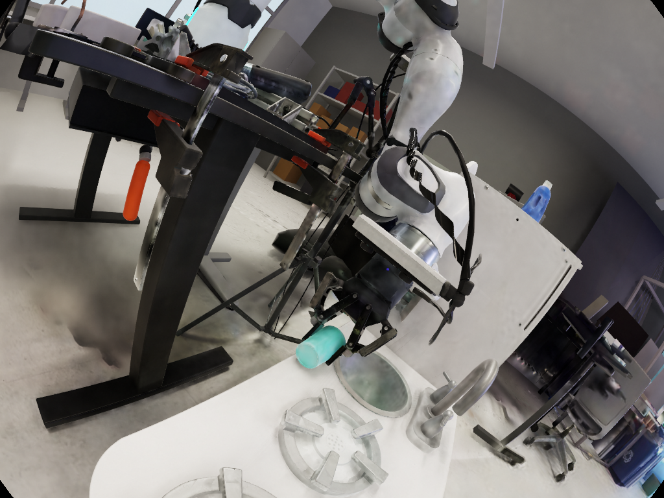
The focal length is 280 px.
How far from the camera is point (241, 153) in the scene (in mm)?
377

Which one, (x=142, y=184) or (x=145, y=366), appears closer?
(x=142, y=184)

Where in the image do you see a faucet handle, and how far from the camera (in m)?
[440,421], 0.329 m

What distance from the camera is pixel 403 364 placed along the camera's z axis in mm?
522

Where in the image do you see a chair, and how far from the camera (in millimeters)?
[527, 441], 1223 millimeters

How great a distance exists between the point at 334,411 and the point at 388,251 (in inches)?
7.93

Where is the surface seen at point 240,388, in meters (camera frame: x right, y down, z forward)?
(-0.103, 0.157, 0.274)

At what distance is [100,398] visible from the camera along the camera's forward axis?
1.361ft

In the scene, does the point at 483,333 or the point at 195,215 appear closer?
the point at 195,215

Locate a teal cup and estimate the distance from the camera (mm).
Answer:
(324, 347), 360 mm

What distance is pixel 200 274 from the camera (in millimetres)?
1113

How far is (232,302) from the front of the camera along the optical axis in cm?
81.6

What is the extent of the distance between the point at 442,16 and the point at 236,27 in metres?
0.39

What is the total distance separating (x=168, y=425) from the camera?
0.18m

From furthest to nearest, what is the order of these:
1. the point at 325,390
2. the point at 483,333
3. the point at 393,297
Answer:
the point at 483,333, the point at 393,297, the point at 325,390

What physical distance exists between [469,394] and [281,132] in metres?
0.40

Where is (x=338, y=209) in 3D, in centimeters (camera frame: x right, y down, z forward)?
(1.8, -11.7, 82.7)

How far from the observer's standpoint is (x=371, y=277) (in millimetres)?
379

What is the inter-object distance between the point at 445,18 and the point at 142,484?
0.75 meters

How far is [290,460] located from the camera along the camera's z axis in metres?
0.21
